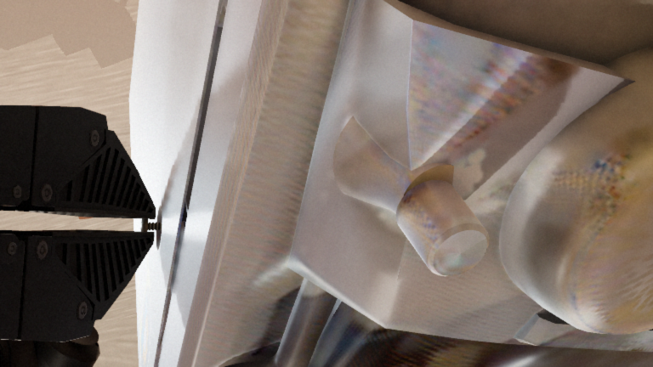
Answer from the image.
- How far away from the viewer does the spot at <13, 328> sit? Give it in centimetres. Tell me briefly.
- Close to 12.5 cm.
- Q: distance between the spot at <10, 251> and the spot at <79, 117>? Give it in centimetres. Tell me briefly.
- Somewhere around 4.4 cm.
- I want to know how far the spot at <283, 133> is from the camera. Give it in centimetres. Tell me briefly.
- About 11.5 cm.
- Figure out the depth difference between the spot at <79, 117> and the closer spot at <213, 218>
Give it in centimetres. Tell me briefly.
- 2.3 cm, approximately.
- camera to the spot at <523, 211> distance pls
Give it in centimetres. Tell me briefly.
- Around 10.1 cm.
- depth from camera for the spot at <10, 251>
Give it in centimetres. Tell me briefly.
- Somewhere near 12.1 cm.
